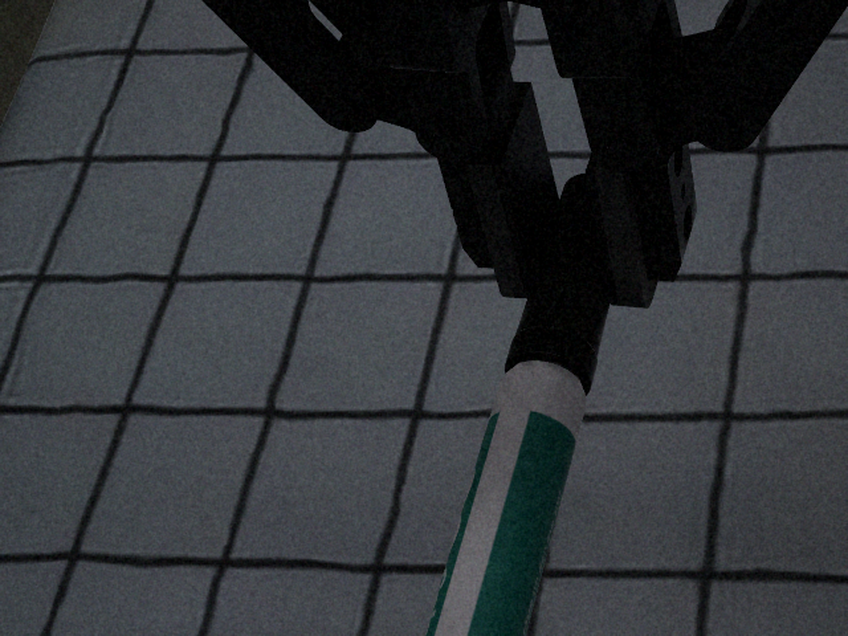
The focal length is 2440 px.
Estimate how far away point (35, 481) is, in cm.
61.1
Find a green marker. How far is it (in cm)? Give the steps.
Position in the image: (513, 504)
Edges: (467, 492), (556, 518)
Apparent span = sqrt((556 - 467)^2 + (518 - 492)^2) = 93 px
True span: about 1.6 cm
Depth = focal length * true span / apparent span = 2440 * 1.6 / 93 = 42.0 cm
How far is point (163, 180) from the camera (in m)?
0.68
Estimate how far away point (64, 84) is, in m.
0.72
